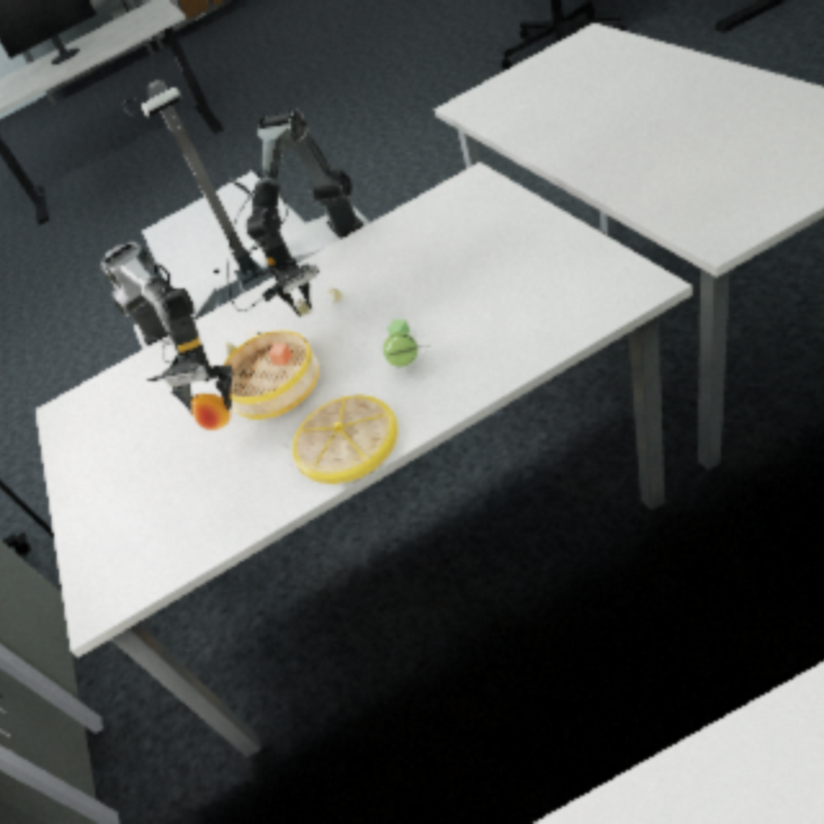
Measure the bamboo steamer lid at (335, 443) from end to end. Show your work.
Real size ≈ 21.6 cm
Edges: (296, 463), (393, 415)
Apparent size = √((393 - 296)² + (463 - 415)²) = 108 px
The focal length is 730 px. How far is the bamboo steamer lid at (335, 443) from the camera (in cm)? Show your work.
Depth = focal length · real size / apparent size = 730 · 21.6 / 108 = 146.0 cm
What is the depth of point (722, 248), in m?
1.492
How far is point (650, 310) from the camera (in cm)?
144.1
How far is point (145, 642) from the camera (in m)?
1.490
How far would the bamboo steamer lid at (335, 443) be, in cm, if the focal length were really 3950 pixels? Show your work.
Depth = focal length · real size / apparent size = 3950 · 21.6 / 108 = 790.0 cm
